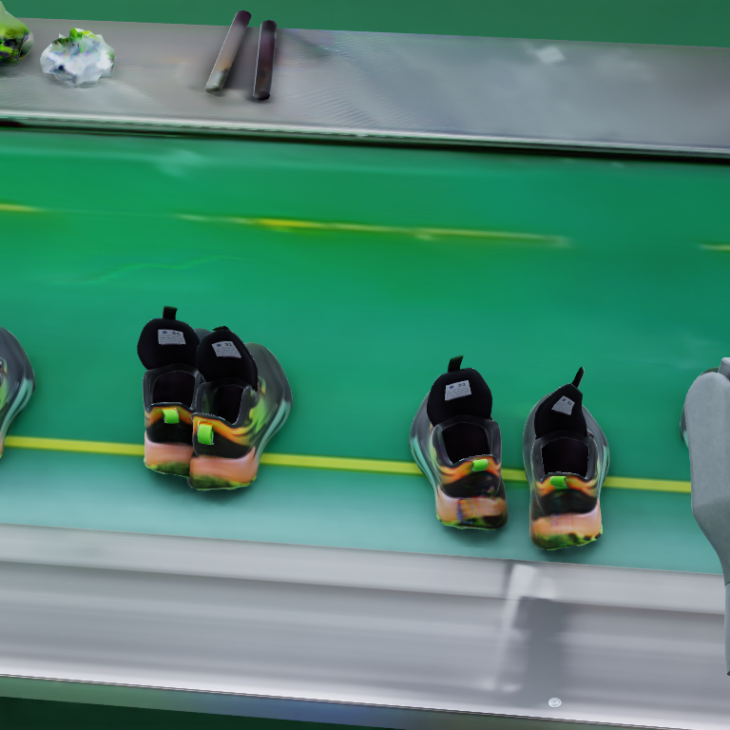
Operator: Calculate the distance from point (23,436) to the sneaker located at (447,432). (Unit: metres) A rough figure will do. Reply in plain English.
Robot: Best guess: 0.5 m.
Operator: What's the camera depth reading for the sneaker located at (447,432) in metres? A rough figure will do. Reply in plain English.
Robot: Roughly 3.4 m from the viewpoint.
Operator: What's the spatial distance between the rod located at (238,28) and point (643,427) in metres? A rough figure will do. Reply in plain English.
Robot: About 1.0 m.
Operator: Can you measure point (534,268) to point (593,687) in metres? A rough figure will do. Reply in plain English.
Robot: I get 0.8 m.
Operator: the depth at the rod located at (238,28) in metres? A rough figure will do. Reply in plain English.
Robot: The camera is 4.0 m from the rod located at (238,28).
